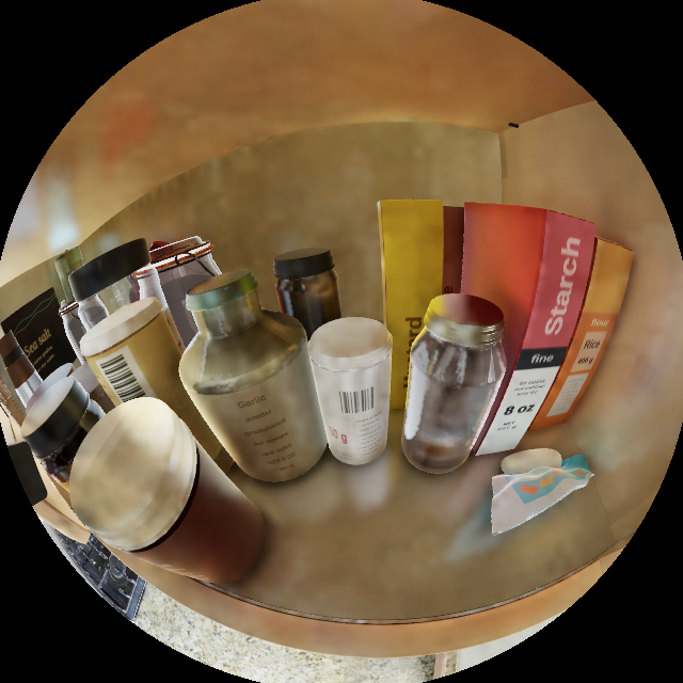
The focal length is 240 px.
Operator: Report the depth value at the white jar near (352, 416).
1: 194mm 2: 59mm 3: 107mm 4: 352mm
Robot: 3
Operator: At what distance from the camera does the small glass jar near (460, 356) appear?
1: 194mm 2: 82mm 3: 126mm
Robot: 2
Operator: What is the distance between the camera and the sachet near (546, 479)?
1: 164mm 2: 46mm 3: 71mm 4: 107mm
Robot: 3
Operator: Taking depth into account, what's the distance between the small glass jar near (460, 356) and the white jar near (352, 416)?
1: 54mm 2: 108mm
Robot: 1
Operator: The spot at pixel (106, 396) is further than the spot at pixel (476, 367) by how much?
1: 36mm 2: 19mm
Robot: 1
